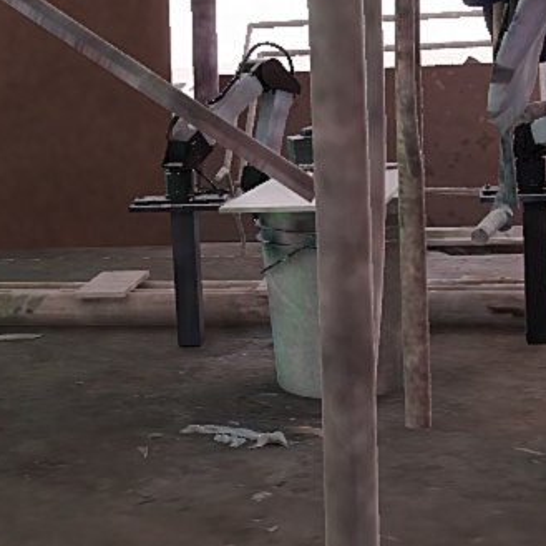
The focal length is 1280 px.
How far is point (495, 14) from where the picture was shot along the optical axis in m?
2.06

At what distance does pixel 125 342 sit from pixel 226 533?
1.12 meters

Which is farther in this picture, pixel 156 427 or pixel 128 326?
pixel 128 326

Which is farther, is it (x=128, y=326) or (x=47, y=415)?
(x=128, y=326)

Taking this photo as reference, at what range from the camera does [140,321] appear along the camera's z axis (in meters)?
3.00

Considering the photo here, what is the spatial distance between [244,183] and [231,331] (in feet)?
1.11

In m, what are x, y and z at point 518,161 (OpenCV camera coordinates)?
(0.503, -0.228, 2.643)

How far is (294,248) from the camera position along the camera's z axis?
232.7cm

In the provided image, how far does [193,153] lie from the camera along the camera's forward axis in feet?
8.96

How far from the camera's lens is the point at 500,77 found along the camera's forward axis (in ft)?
6.23

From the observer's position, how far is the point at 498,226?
2.02 metres

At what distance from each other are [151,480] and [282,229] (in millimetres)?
556

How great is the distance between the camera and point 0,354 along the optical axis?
111.12 inches

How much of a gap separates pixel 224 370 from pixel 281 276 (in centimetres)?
32.1

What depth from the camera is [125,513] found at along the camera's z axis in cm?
189.1

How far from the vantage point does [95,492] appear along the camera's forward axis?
198.1cm

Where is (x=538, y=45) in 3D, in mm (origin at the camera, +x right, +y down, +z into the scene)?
(407, -349, 1966)

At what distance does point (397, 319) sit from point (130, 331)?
811mm

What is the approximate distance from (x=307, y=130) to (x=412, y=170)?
1.440ft

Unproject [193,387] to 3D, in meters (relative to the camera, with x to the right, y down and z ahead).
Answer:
(-0.155, 0.222, 2.506)
